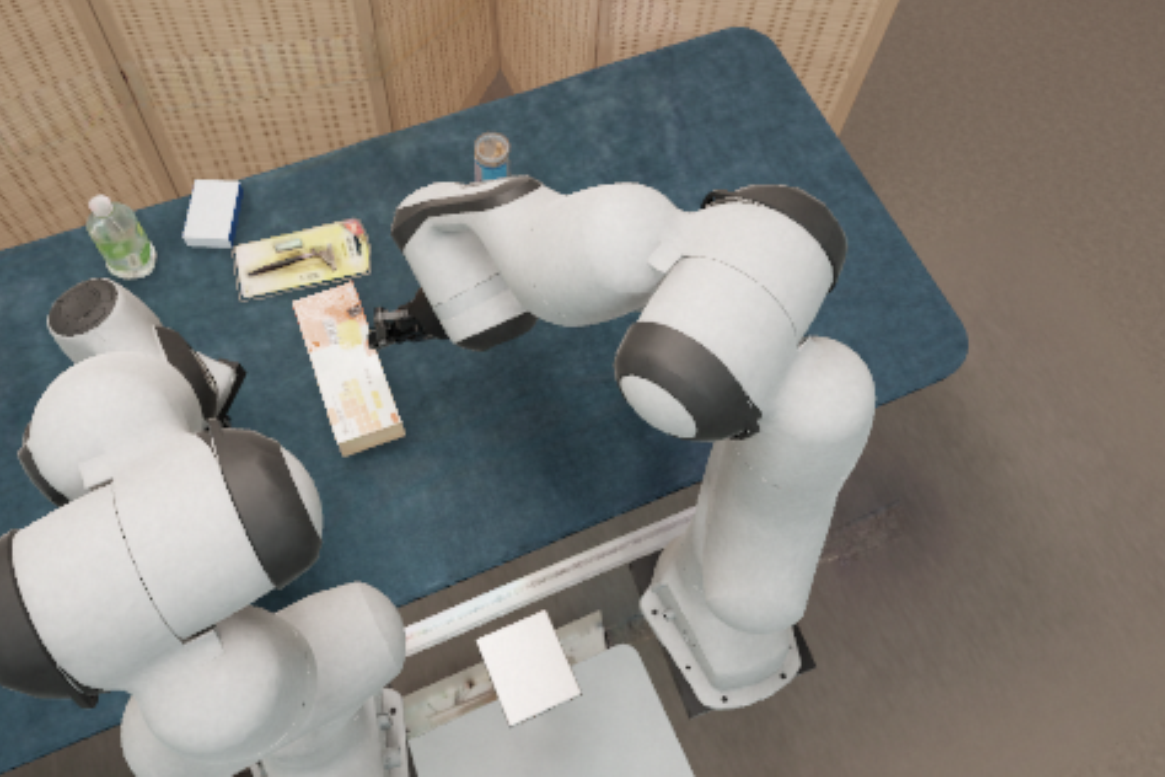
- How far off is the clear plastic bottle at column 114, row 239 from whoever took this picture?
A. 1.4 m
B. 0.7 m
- A. 1.4 m
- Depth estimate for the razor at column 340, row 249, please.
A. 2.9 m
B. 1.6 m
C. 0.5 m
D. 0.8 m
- B. 1.6 m
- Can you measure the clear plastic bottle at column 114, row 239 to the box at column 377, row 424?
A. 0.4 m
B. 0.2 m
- A. 0.4 m
